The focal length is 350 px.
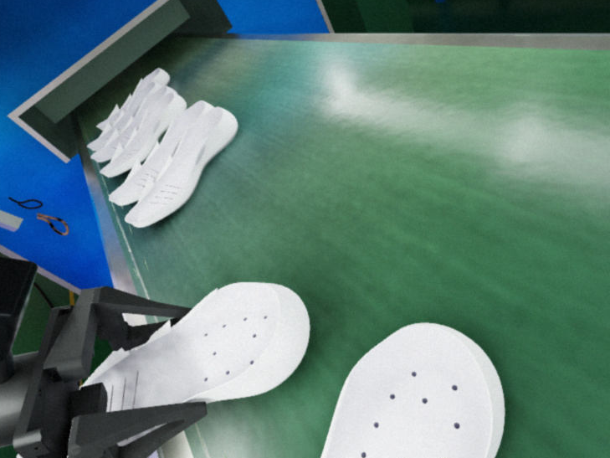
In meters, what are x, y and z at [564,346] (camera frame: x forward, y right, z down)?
(0.204, 0.151, 0.068)

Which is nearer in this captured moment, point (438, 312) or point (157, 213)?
point (438, 312)

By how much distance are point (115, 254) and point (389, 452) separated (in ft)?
1.570

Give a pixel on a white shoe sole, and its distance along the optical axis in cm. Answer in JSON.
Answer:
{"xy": [212, 134], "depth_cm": 55.8}

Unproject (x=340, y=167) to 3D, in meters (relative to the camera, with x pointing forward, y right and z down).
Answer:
(0.407, 0.042, -0.071)

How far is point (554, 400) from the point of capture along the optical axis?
0.191m

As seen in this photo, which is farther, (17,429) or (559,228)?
(559,228)

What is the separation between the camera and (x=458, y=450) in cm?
18.5

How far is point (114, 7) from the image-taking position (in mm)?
920

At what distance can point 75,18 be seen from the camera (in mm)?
889

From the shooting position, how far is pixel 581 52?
1.121ft

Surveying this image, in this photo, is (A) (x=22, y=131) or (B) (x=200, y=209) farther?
(A) (x=22, y=131)

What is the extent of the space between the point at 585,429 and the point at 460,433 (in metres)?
0.061

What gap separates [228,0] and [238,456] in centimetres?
117.7

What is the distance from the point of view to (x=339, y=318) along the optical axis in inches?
11.22

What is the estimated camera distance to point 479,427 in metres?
0.185

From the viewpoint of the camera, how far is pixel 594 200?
248 mm

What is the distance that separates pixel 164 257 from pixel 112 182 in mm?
364
